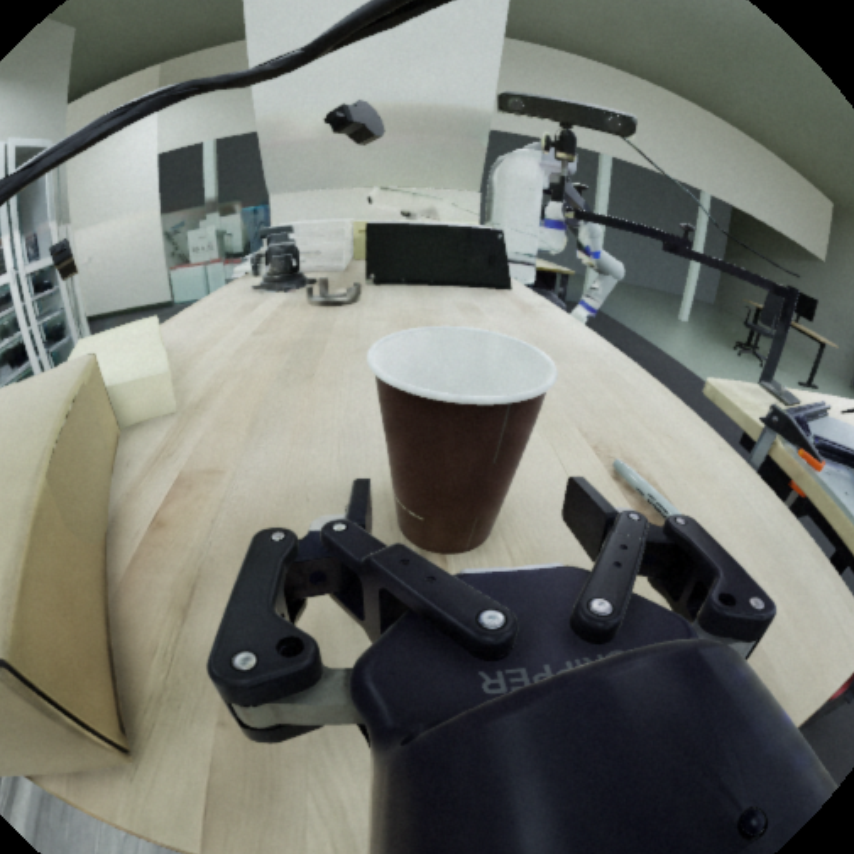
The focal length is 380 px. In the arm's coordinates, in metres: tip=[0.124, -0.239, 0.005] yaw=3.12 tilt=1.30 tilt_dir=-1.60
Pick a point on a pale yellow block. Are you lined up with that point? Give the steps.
Pale yellow block: pixel (127, 371)
Spot straight below the gripper: (453, 564)
Gap right in the image ≈ -0.298 m
Gap up in the image ≈ 0.164 m
Image right, in the arm's axes = (cos(yaw), sin(yaw)) = (cos(3.12), sin(3.12)) = (-1.000, 0.022)
Image up, in the arm's axes = (-sin(yaw), cos(yaw)) = (-0.022, -1.000)
Move = gap right · image right + gap up · image up = -0.298 · (-1.000, 0.022) + 0.164 · (-0.022, -1.000) = (0.294, -0.171) m
Target = tip + move = (0.124, -0.239) + (0.294, -0.171) = (0.418, -0.410) m
Distance to move = √(0.294² + (-0.171)²) = 0.340 m
Lined up (within 0.02 m)? 0.340 ≥ 0.02, so no
